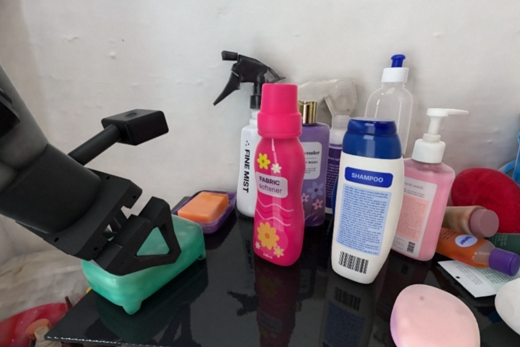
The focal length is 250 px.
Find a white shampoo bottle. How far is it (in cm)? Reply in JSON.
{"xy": [373, 221], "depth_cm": 24.9}
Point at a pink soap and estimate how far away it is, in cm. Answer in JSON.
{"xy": [446, 343], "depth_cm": 19.3}
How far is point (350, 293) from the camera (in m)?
0.272
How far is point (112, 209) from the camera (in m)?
0.188
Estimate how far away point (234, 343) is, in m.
0.218
